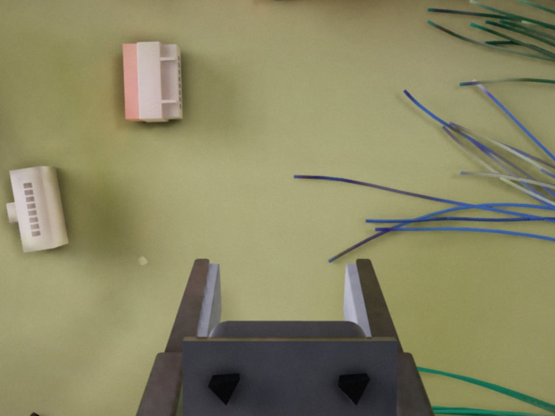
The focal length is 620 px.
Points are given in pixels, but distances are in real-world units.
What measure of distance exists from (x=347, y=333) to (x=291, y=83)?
0.624ft

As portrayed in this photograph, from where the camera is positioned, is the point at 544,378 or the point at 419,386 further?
the point at 544,378

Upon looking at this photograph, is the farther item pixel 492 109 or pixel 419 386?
pixel 492 109

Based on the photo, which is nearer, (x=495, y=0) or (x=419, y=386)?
(x=419, y=386)

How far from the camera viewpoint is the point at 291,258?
10.58 inches

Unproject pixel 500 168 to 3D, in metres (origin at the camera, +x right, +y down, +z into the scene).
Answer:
(0.095, -0.017, 0.266)

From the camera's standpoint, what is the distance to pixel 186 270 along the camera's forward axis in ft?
0.884

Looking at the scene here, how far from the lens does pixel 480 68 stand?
26.3cm

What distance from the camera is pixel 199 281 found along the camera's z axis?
176mm

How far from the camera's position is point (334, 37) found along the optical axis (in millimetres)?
263

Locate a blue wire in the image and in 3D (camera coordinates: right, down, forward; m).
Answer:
[413,221], at (0.057, 0.006, 0.263)

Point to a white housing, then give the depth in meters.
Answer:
[37, 205], 0.251 meters

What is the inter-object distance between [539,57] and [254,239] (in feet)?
0.465

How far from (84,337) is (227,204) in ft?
0.281

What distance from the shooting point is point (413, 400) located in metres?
0.127

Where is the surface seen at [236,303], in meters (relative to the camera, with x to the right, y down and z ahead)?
(-0.018, 0.041, 0.270)

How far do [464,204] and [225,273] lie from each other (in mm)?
106

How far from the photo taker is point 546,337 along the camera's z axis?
27.0cm

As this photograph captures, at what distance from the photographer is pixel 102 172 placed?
0.267m
